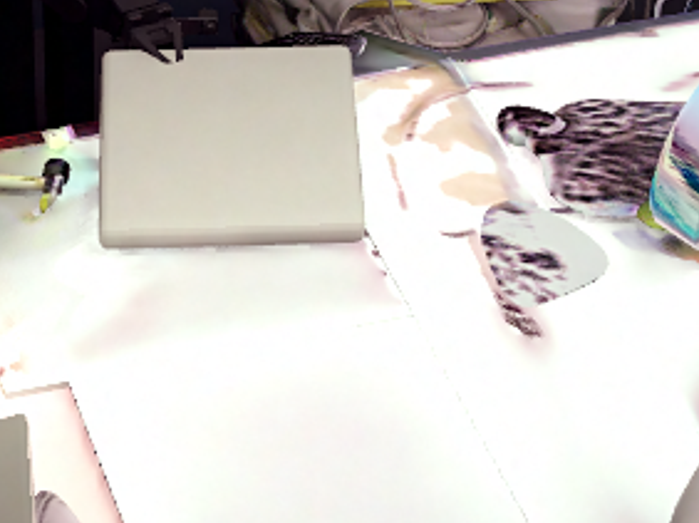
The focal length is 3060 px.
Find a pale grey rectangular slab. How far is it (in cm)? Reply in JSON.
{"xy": [266, 137], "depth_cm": 387.5}
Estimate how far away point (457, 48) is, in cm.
430.0
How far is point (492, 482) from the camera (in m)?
3.406
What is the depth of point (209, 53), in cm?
401.5
